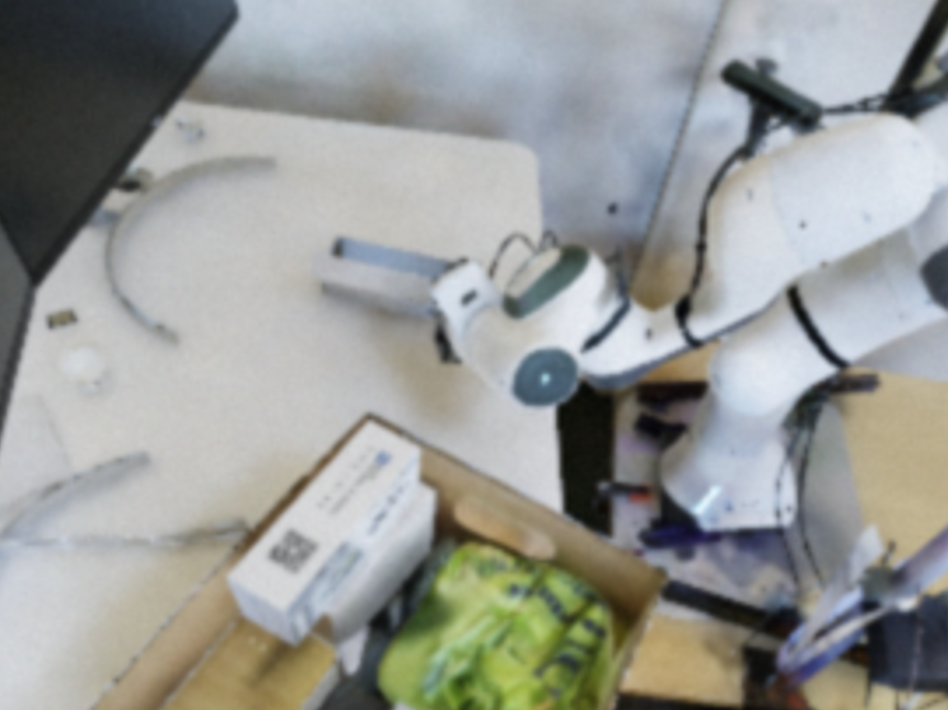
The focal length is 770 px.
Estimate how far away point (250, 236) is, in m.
1.180
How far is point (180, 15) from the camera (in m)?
1.012
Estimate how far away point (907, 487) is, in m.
1.366
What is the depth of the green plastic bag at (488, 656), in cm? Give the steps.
Actual size ≈ 19.0 cm
Edge pixels: (406, 625), (601, 700)
Apparent size = √((601 − 406)² + (700 − 625)²) = 209 px
Distance from the camera = focal length × actual size / apparent size = 770 × 19.0 / 209 = 70.0 cm
